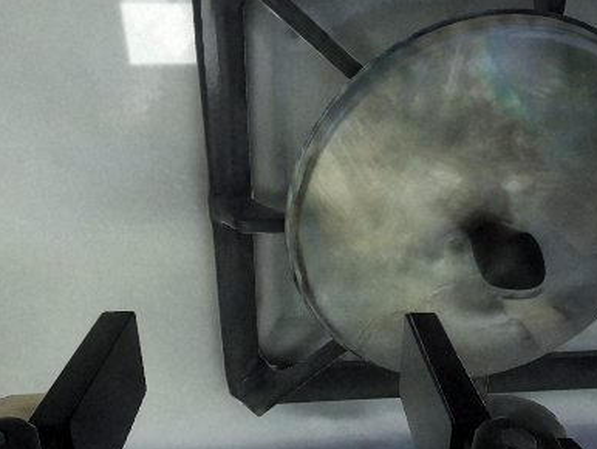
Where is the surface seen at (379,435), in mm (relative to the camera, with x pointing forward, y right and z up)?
(319, 49, -127)

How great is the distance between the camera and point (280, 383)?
10.44 inches

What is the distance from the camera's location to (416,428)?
4.06 inches

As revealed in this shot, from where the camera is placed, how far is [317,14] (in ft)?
0.84

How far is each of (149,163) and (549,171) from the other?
16.4 centimetres

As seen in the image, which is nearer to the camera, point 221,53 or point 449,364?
point 449,364

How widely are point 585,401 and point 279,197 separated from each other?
0.724 feet

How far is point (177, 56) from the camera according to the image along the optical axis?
0.23m

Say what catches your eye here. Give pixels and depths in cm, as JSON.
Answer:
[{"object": "silver pot lid", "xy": [464, 150], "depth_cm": 20.2}]

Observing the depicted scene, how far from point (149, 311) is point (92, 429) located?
0.623 ft

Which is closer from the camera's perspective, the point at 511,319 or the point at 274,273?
the point at 511,319

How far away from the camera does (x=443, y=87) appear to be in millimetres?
197

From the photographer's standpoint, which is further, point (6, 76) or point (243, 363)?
point (243, 363)

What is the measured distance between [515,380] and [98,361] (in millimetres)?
265

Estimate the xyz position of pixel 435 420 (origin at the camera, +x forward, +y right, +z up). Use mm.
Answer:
(89, 23, -33)

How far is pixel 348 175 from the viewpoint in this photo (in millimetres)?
207

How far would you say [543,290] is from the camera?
227 millimetres

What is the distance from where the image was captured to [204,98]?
23.1 centimetres
